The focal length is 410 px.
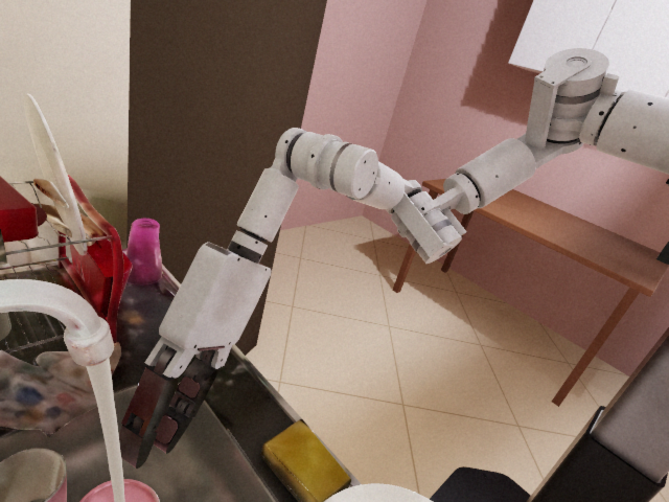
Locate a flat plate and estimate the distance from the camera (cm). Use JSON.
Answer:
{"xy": [69, 213], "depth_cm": 57.7}

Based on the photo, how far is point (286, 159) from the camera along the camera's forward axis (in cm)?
55.4

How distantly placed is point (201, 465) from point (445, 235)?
0.567 meters

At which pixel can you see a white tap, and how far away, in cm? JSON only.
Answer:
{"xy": [85, 326], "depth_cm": 24.0}

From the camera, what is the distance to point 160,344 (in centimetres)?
49.4

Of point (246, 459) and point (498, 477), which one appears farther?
point (498, 477)

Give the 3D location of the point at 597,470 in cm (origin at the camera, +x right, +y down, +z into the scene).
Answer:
(52.7, 43.9, 82.1)

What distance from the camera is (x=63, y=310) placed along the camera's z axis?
0.741ft

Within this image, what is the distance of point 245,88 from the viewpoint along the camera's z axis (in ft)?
3.622

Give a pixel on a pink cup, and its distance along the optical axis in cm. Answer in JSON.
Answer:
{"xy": [144, 231], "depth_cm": 81.0}

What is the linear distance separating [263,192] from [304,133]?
0.097m

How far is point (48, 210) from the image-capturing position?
68.0 centimetres

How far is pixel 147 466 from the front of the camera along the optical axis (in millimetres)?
633

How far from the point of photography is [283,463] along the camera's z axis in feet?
1.807

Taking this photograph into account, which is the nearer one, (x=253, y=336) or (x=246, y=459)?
(x=246, y=459)

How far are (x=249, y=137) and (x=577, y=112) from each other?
0.840 metres

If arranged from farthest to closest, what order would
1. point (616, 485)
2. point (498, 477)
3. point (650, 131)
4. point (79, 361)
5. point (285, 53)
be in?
point (498, 477) → point (285, 53) → point (616, 485) → point (650, 131) → point (79, 361)

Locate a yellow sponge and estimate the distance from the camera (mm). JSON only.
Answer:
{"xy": [292, 448], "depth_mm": 577}

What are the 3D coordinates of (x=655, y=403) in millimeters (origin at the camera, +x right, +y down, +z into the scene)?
(580, 275, 740)

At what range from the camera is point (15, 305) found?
209 millimetres

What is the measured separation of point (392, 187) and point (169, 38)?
556mm
